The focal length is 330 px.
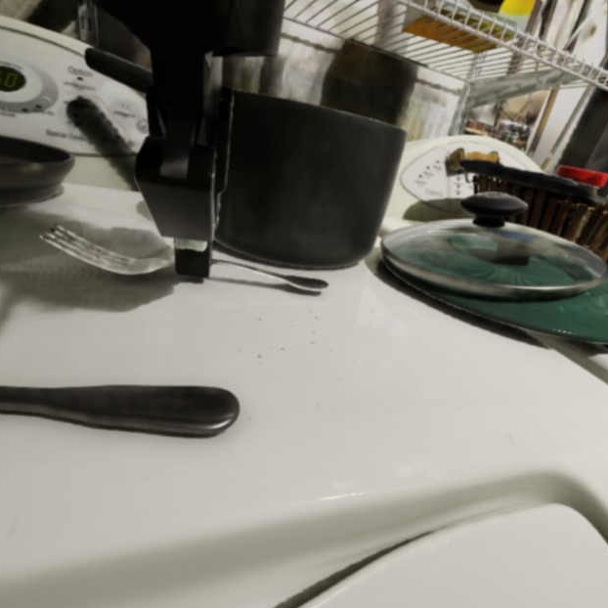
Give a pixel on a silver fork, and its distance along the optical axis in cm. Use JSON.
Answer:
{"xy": [132, 266], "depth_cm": 21.3}

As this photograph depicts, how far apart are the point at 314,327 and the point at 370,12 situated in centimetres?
84.5

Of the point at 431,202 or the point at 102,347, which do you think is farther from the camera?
the point at 431,202

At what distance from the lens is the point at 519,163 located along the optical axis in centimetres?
62.3

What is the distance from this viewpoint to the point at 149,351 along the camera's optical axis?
15.0 cm

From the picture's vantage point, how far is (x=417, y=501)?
0.121 m

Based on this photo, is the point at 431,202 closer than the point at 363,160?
No

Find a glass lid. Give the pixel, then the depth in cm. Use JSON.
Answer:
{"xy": [456, 258], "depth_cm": 26.0}

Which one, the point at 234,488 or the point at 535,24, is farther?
the point at 535,24

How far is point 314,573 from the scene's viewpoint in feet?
0.356

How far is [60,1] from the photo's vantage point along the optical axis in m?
0.564

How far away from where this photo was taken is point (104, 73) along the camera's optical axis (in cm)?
34.4

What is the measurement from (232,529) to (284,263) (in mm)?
205

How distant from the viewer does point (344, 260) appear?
0.288 metres

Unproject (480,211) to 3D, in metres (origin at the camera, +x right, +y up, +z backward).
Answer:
(0.150, 0.079, -0.280)

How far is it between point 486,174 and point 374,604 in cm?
48.8

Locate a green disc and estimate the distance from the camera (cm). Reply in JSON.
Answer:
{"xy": [600, 310], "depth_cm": 23.6}

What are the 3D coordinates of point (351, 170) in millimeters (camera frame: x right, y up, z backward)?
(35, 99, -244)

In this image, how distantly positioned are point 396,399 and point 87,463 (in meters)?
0.119

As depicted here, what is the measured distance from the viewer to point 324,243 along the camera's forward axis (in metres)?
0.267
